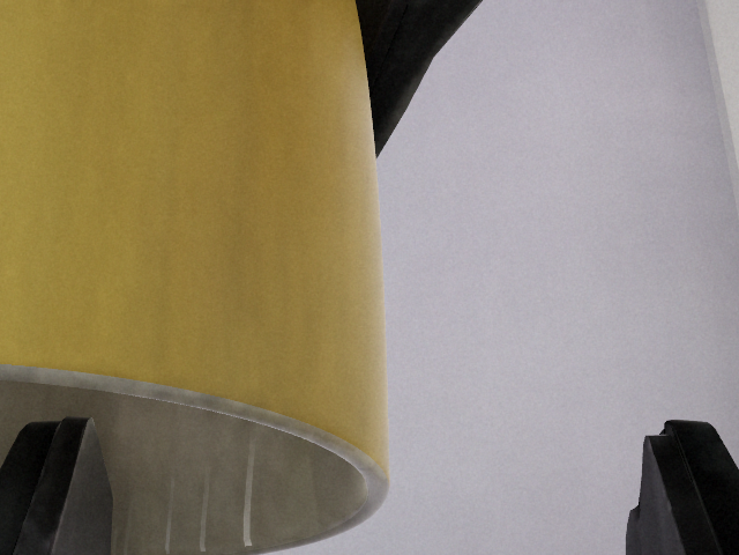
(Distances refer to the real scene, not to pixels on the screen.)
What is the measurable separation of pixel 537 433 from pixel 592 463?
37mm

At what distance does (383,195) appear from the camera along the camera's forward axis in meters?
0.663

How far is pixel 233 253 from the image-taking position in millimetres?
84

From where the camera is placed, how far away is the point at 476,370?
0.610 metres

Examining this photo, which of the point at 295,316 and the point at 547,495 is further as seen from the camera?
the point at 547,495

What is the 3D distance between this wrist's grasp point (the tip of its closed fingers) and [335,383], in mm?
27

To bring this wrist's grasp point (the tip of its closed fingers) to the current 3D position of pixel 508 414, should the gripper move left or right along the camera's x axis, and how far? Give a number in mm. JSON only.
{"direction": "right", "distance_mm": 87}

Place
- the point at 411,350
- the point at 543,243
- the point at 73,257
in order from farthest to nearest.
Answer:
the point at 543,243, the point at 411,350, the point at 73,257

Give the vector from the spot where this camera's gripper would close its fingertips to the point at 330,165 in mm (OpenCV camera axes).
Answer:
(-4, -37, -12)

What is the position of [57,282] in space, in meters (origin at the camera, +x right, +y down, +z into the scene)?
(-0.024, 0.000, 0.075)

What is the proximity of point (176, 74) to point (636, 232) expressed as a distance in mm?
606

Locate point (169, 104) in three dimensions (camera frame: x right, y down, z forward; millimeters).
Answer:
(-18, -16, 86)

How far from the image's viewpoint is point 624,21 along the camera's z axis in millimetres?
743

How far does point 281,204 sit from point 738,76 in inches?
25.69

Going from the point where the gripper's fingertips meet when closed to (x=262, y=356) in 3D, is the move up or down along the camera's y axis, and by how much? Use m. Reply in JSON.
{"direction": "up", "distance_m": 0.019}

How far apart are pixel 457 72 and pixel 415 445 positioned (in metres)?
0.288

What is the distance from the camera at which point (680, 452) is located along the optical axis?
9.9cm

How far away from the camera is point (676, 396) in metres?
0.609

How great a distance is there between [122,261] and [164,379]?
0.41 inches

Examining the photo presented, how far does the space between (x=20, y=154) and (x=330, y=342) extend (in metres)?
0.032

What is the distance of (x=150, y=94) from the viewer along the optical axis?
0.282ft

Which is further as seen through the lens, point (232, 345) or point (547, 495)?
point (547, 495)

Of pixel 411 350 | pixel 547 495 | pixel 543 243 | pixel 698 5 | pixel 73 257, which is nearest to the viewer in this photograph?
pixel 73 257

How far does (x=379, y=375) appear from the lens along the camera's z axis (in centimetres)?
10.2

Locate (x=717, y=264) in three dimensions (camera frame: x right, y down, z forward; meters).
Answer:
(0.236, -0.009, 0.652)

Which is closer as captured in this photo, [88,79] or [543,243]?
[88,79]

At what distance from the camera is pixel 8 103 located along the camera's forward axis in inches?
3.17
